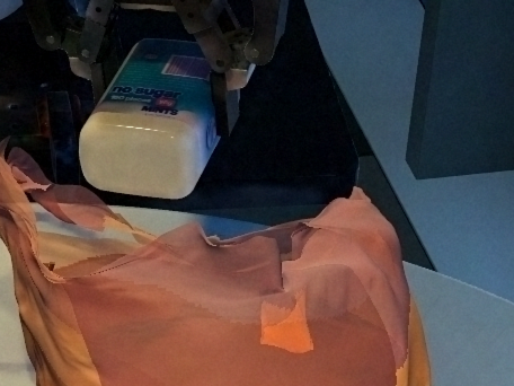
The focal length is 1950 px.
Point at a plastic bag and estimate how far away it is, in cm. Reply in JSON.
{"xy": [167, 371], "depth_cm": 93.9}
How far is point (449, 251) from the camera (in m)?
2.922
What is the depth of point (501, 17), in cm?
290.2
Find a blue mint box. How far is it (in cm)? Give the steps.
Position in the image: (135, 139)
Edges: (93, 110), (216, 124)
Size in pixels = sqrt((216 - 93)^2 + (124 - 110)^2) = 124 px
Physical size ≈ 6.2 cm
Distance from the camera = focal length * physical size / size in pixels = 1950 * 6.2 / 124 = 97.5 cm
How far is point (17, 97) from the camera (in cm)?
140.5
